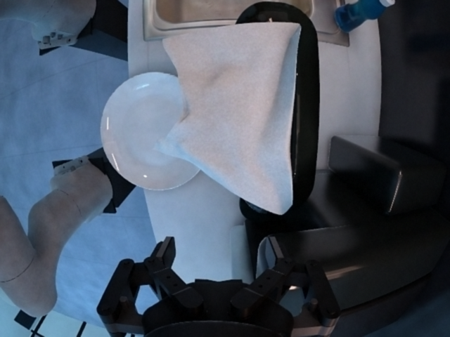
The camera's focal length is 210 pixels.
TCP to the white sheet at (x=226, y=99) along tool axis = 47 mm.
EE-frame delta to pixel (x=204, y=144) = Left 19 mm, then up 89 mm, then forward 57 mm.
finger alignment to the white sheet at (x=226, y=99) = Right 5 mm, then up 137 mm.
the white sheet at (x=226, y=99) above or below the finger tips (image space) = Above.
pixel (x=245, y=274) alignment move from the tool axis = Right 42 mm, then down 152 mm.
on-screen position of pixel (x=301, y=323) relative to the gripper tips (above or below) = Below.
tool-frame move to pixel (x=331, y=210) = Right 178 mm, then down 19 mm, then forward 115 mm.
